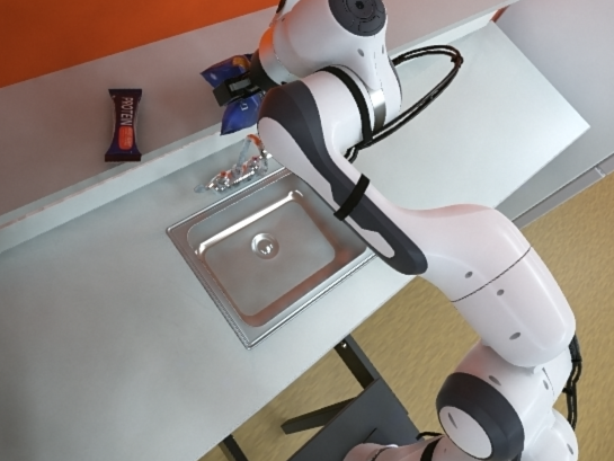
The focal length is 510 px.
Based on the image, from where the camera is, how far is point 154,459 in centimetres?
107.6

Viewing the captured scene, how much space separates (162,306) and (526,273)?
88.6 cm

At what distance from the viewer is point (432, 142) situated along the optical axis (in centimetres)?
164.3

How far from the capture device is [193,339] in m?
1.187

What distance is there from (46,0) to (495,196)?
1.367 metres

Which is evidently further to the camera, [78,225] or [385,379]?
[385,379]

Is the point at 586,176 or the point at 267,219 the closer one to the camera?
the point at 267,219

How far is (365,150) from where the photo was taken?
154.9cm

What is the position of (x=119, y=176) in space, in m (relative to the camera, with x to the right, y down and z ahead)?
(-0.427, -0.126, 1.184)

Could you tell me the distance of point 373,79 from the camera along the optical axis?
553 millimetres

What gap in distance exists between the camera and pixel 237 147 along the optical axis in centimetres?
142.3

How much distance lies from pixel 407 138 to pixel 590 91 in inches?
32.56

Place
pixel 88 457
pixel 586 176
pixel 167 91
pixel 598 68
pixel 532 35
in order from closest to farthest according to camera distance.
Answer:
pixel 167 91 → pixel 88 457 → pixel 598 68 → pixel 532 35 → pixel 586 176

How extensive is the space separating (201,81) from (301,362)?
70.0 centimetres

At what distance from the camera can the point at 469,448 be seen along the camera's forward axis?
571 mm

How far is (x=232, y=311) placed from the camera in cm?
123.5

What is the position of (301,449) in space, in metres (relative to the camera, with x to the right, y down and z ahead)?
(-0.010, 0.476, 1.147)
